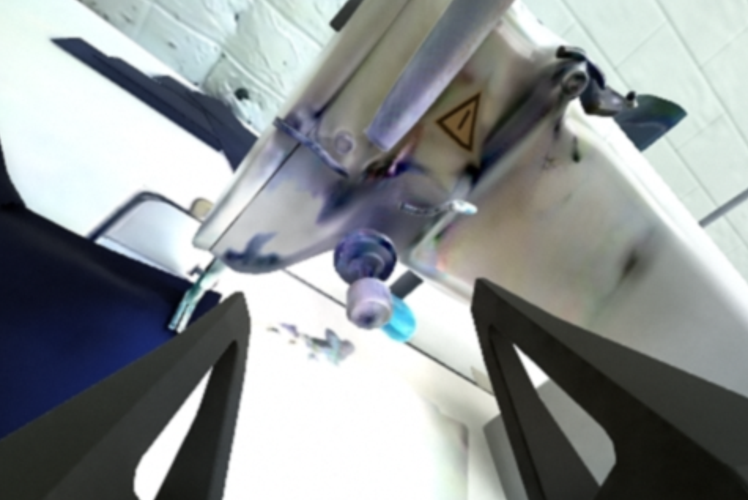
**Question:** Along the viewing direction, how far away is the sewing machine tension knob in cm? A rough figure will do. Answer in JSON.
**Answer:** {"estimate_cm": 11}

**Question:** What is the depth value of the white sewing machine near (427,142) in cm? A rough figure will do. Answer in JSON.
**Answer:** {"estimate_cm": 12}

